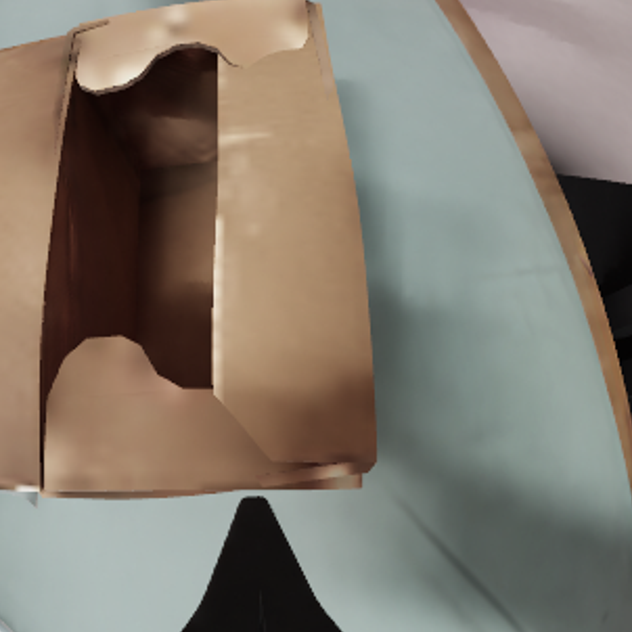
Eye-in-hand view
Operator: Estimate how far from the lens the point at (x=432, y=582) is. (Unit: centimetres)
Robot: Around 28.5 cm.
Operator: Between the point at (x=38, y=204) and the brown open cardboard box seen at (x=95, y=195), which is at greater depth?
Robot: The brown open cardboard box seen at (x=95, y=195).
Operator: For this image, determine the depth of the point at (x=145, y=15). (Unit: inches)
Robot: Around 7.8 in.
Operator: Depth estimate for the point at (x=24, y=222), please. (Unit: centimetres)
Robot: Around 16.6 cm.
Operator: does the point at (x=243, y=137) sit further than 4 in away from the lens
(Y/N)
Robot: Y.
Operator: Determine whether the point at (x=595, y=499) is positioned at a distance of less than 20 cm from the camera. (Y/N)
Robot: N.
